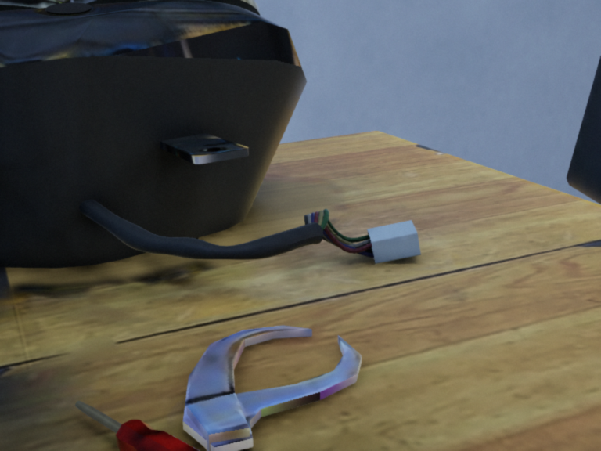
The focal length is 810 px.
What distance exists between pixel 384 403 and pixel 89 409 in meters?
0.083

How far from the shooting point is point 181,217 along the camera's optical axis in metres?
0.367

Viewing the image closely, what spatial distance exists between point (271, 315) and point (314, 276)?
4.1 centimetres

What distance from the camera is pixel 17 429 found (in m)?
0.227

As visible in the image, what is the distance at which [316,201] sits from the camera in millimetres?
434

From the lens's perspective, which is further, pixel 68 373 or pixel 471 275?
pixel 471 275

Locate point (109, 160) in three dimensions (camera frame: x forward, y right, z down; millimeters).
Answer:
(328, -77, -26)

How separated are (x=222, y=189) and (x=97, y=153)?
6.9cm

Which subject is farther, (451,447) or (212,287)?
(212,287)

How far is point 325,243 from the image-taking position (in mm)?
369

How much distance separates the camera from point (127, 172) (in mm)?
336

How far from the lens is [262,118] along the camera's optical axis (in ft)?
1.221

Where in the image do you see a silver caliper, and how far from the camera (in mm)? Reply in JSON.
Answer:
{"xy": [211, 380], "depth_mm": 241}

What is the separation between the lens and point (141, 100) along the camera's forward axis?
324mm

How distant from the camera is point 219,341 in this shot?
0.267 metres

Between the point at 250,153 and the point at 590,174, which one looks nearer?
the point at 590,174

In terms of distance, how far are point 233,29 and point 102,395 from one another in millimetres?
169

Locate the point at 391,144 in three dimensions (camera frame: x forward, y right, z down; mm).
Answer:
(563, 63, -56)
